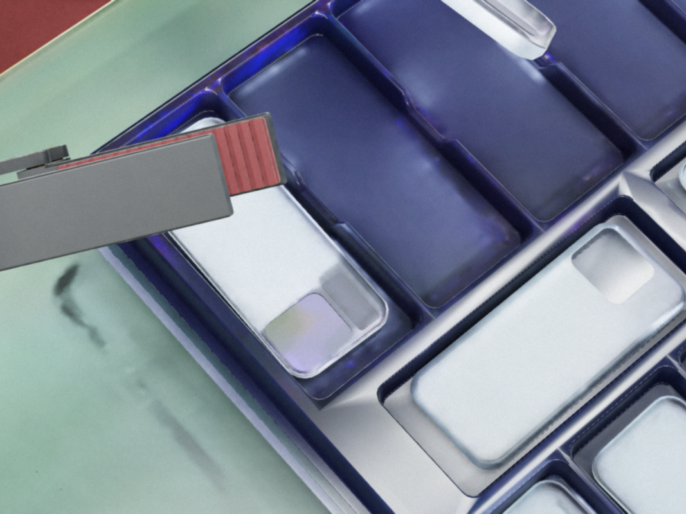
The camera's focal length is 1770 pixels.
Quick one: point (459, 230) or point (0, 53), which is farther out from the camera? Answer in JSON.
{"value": "point (0, 53)"}
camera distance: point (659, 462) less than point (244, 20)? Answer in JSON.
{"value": true}
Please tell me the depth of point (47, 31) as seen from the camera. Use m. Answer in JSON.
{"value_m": 1.716}
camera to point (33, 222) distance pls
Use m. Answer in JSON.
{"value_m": 0.484}
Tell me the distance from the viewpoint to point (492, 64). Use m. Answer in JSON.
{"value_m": 0.846}
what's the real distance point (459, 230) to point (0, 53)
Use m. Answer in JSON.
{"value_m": 0.991}
